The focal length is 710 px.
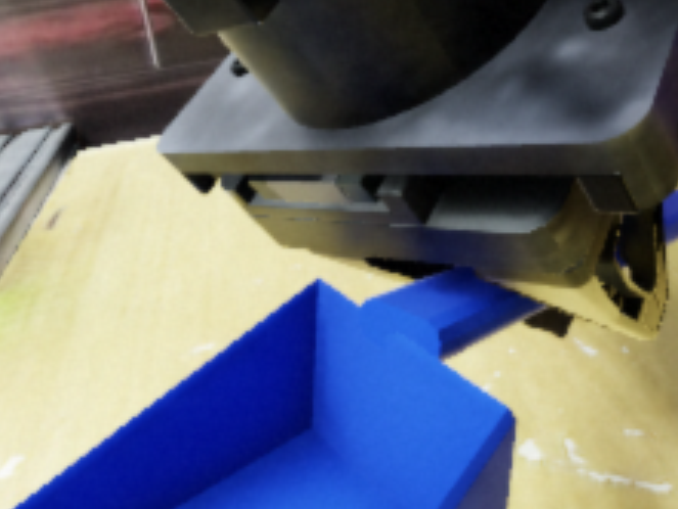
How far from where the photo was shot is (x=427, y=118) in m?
0.098

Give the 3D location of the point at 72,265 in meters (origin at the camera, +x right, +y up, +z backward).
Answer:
(-0.137, -0.001, -0.416)

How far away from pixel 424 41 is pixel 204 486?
0.285 ft

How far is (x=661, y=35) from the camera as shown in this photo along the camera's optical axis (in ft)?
0.261

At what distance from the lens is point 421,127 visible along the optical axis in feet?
0.320

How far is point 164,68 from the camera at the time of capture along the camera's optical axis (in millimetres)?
643

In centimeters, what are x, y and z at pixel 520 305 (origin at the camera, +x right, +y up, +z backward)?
(3.5, -0.9, -13.4)

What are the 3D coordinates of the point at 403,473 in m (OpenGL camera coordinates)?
(0.012, -0.036, -0.128)

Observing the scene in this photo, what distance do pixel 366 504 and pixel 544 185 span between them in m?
0.067

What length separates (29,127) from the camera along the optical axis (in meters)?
0.654

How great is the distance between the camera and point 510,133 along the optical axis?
8.5 cm

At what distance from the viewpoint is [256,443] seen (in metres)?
0.144

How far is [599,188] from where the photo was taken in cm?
8.3

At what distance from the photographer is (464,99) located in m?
0.096
